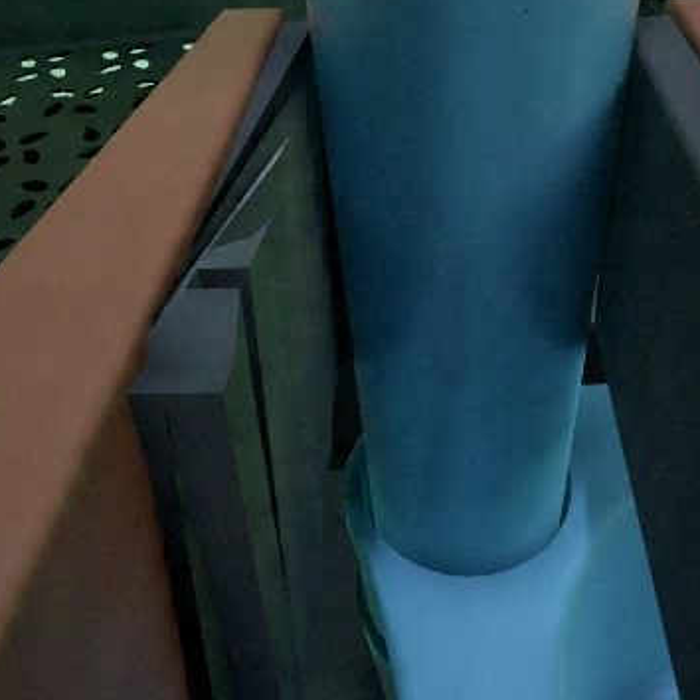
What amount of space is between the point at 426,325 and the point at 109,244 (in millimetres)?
28

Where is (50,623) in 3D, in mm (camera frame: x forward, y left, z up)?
(26, 8, -7)

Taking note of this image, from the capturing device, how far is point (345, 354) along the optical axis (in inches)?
2.79

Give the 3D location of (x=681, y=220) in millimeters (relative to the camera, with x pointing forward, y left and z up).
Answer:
(43, -16, 6)

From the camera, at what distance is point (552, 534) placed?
8.5 cm

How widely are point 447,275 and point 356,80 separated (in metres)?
0.014

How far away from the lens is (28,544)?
0.025 m

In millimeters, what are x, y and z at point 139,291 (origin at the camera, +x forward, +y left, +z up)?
(33, 7, 2)

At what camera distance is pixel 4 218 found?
0.710 feet

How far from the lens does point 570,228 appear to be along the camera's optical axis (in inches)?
2.17

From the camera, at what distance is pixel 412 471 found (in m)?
0.073

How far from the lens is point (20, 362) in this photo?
3.1cm

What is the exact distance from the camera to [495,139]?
4.8 centimetres

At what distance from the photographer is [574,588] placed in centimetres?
8.1
